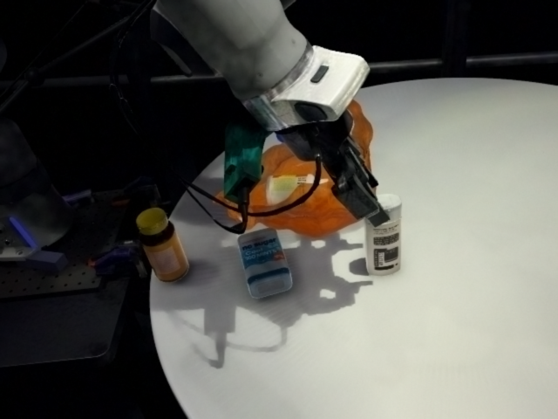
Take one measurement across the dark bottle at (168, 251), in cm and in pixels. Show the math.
Physical size: about 4.9 cm
Edges: (148, 260), (182, 246)
Size in pixels = sqrt((182 - 148)^2 + (260 - 246)^2) = 37 px
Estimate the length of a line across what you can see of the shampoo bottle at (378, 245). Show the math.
Physical size: about 4.6 cm
Edges: (365, 246), (400, 245)
Size in pixels = sqrt((400 - 365)^2 + (246 - 245)^2) = 35 px
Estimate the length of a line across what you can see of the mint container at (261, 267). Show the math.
Physical size: about 5.7 cm
Edges: (243, 267), (285, 257)
Size in pixels = sqrt((285 - 243)^2 + (267 - 257)^2) = 43 px
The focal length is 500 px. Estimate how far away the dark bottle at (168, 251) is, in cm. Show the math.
Distance from the camera = focal length * physical size / size in pixels = 500 * 4.9 / 37 = 66.2 cm
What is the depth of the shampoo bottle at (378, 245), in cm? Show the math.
Distance from the camera = focal length * physical size / size in pixels = 500 * 4.6 / 35 = 65.7 cm
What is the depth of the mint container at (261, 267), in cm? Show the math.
Distance from the camera = focal length * physical size / size in pixels = 500 * 5.7 / 43 = 66.3 cm
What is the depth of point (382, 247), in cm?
63.5
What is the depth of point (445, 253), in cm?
68.5
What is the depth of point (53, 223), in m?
0.949
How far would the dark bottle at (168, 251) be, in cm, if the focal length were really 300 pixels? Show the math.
Distance from the camera = focal length * physical size / size in pixels = 300 * 4.9 / 37 = 39.7 cm
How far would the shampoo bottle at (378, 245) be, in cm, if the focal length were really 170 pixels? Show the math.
Distance from the camera = focal length * physical size / size in pixels = 170 * 4.6 / 35 = 22.3 cm
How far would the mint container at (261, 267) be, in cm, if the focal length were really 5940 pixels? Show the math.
Distance from the camera = focal length * physical size / size in pixels = 5940 * 5.7 / 43 = 787.4 cm
